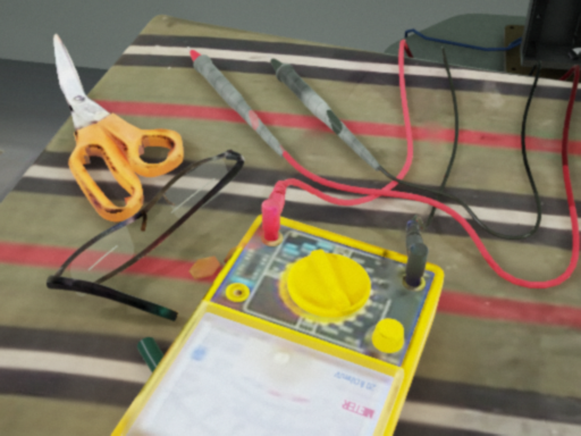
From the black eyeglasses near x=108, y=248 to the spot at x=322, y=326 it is 5.5 in.
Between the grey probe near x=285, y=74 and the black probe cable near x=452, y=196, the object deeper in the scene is the grey probe.
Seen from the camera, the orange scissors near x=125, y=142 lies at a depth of 20.0 in.
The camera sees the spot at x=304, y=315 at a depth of 14.3 in.
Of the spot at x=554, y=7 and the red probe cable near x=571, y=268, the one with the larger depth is the spot at x=554, y=7.
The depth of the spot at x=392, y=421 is 12.9 in.
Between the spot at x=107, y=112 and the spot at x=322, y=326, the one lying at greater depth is the spot at x=107, y=112.
